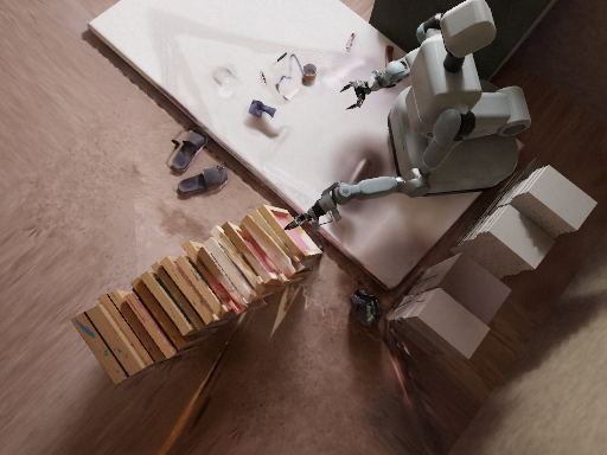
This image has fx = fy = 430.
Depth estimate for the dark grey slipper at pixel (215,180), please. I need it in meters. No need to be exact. 2.3
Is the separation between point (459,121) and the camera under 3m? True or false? true
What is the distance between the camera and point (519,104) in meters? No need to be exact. 2.0
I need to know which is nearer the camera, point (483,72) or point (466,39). point (466,39)
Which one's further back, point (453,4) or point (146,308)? point (453,4)
